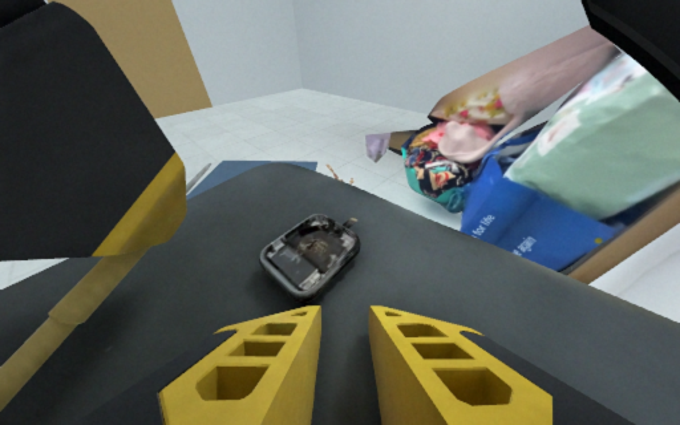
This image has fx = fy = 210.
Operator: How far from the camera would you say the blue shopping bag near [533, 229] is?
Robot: Close to 61.0 centimeters.
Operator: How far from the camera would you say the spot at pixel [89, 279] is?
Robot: Close to 7.3 centimeters.
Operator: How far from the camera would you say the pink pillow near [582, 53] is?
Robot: Close to 52.1 centimeters.
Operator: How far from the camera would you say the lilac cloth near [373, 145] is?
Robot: Close to 160.0 centimeters.
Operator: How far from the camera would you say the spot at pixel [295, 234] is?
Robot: Close to 12.0 centimeters.
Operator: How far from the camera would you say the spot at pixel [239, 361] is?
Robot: Close to 4.2 centimeters.
